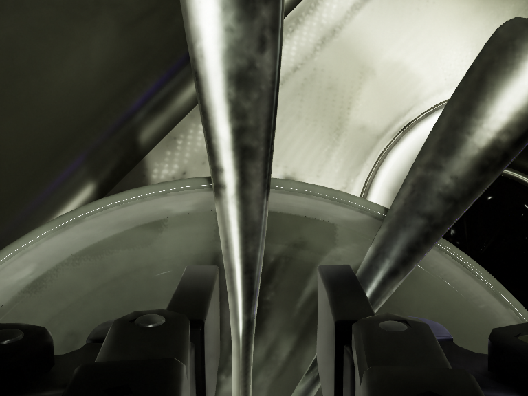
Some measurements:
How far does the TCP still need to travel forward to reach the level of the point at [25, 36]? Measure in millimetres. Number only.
7

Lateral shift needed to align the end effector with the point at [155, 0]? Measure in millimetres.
left 30

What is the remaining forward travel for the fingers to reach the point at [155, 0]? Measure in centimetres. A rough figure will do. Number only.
4

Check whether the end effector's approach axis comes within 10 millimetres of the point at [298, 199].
No.

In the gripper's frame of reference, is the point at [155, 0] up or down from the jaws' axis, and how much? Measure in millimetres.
up 72

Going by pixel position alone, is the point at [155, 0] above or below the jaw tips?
Above.

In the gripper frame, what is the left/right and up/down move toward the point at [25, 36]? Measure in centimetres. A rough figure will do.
left 5, up 6

